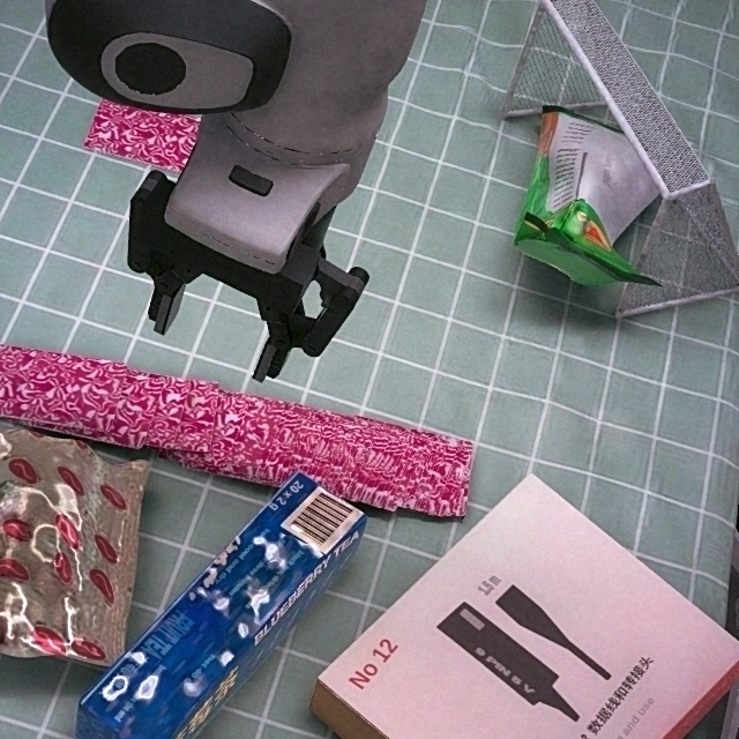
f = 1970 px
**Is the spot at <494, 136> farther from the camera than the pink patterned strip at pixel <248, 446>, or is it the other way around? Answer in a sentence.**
The spot at <494, 136>, it's more distant.

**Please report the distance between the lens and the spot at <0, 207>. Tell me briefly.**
Roughly 1.33 m from the viewpoint.

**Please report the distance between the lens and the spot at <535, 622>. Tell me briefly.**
Roughly 1.14 m.

